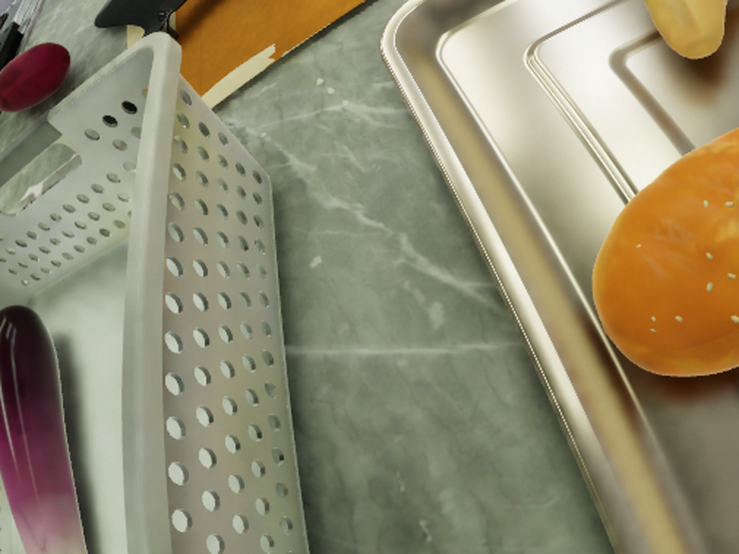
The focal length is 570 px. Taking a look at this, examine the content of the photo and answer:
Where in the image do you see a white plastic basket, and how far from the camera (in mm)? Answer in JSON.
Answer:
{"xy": [196, 285], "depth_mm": 159}

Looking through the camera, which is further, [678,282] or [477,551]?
[477,551]

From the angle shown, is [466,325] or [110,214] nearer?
[466,325]

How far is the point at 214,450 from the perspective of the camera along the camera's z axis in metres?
0.14

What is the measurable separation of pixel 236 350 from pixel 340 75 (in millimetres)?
141

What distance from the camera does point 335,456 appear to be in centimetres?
17.8

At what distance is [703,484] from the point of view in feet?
0.41

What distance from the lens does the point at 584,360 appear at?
0.479 feet

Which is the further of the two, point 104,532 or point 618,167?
point 104,532

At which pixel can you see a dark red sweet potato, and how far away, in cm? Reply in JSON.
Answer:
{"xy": [31, 67], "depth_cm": 37.9}

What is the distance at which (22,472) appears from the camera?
20.4cm

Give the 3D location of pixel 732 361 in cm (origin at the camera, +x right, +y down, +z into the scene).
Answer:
(8.5, 2.0, 11.4)

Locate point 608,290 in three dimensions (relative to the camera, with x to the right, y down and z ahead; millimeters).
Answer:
(57, 3, 129)

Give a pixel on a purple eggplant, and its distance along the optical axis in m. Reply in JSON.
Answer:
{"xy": [29, 355], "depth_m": 0.234}

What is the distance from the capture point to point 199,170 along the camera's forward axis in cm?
18.0

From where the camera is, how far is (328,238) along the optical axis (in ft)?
0.70

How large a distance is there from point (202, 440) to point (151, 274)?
4.4cm

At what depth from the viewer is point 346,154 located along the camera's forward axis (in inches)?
8.92

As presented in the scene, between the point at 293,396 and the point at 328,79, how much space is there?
0.14 meters

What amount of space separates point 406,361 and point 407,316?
15 millimetres
